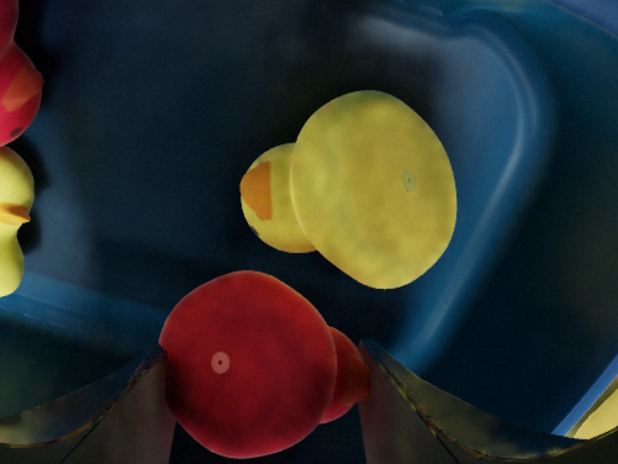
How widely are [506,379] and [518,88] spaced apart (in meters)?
0.080

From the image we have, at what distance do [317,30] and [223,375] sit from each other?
0.084m

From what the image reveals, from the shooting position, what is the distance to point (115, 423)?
86mm

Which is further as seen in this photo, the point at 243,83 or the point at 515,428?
the point at 243,83

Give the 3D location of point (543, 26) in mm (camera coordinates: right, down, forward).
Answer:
(48, -41, 95)

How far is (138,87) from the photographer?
0.128m

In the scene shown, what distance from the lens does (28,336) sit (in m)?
0.164

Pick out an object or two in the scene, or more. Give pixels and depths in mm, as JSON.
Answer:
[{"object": "red duck", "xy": [270, 362], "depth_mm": 110}, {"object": "yellow rubber duck", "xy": [355, 175], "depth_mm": 101}]

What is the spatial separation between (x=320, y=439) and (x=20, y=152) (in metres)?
0.132

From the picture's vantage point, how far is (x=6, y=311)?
0.544 feet

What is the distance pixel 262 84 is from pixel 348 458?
121mm

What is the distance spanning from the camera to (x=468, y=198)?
0.147 metres

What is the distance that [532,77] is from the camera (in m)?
0.125

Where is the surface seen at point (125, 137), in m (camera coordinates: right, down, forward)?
(-0.050, -0.025, 0.136)

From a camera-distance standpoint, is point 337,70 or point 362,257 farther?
point 337,70

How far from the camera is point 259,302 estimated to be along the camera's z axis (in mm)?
115

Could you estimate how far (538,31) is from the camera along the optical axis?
0.336 feet

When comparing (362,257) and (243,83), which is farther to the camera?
(243,83)
